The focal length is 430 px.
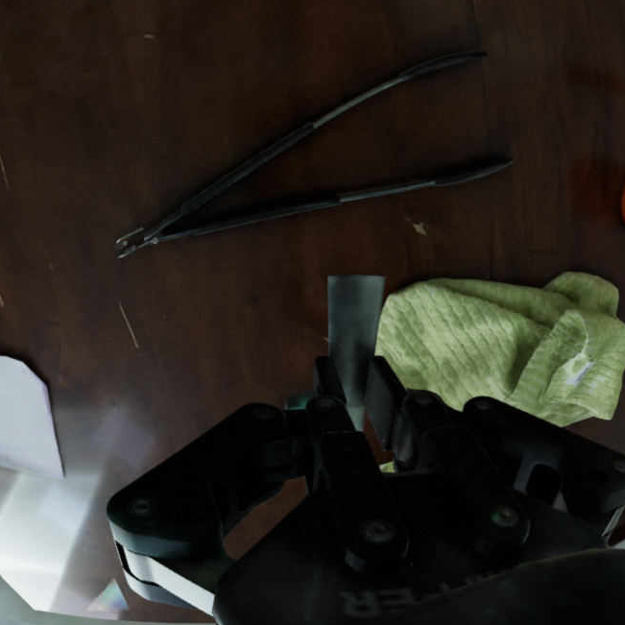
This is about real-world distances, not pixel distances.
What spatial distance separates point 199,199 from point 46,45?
183mm

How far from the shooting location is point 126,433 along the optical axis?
0.399 metres

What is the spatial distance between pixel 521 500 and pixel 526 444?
0.028 meters

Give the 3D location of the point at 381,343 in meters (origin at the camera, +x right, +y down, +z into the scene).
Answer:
(0.059, 0.026, 0.365)

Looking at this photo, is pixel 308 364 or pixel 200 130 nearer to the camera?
pixel 200 130

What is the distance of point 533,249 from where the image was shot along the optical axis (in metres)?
0.360

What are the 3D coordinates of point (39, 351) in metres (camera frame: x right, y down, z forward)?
(-0.257, 0.040, 0.352)

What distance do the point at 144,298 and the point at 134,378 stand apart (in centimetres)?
8.4

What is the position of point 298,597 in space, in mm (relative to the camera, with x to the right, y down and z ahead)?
(-1, 48, 62)

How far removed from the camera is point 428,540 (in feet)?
0.248

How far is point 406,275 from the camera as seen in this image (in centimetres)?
35.8

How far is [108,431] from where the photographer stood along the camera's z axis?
1.302 feet

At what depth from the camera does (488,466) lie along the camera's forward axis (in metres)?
0.088

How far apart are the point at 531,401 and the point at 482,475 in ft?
1.114

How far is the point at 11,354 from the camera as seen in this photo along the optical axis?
35.1cm

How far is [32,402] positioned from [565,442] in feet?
1.478

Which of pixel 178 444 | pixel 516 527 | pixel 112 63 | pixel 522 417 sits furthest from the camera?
pixel 178 444

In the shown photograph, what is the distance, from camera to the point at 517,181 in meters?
0.333

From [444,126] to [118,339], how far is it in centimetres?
32.7

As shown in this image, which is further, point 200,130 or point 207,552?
point 200,130

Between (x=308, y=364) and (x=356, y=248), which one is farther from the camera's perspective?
(x=308, y=364)

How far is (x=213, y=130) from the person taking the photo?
0.963 ft

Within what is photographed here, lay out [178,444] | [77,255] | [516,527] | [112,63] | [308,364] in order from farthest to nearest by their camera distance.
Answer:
[178,444] → [308,364] → [77,255] → [112,63] → [516,527]
